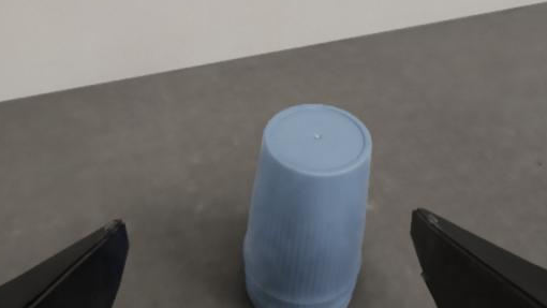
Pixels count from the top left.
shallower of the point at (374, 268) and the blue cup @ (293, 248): The blue cup @ (293, 248)
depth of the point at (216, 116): 46.0 cm
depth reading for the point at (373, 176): 39.8 cm
